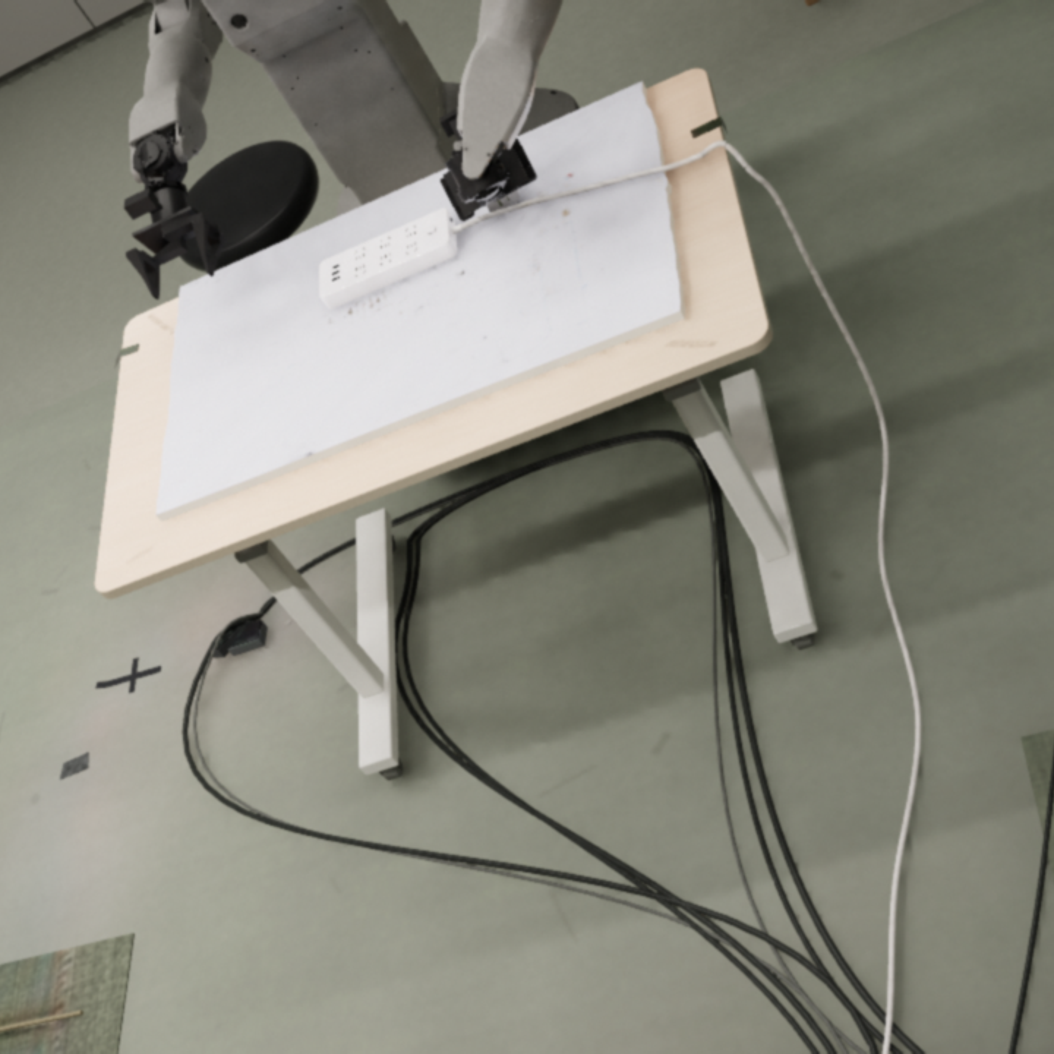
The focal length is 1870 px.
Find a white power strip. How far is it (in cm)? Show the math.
Pixel: (349, 274)
Endpoints: (319, 287), (460, 227)
Size in pixels = sqrt((460 - 319)**2 + (287 - 227)**2) = 153 px
Real size ~ 22.7 cm
Depth = focal length * real size / size in pixels = 1870 * 22.7 / 153 = 277.4 cm
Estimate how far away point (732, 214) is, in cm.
245.6
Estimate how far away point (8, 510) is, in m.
4.09
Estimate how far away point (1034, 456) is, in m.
2.79
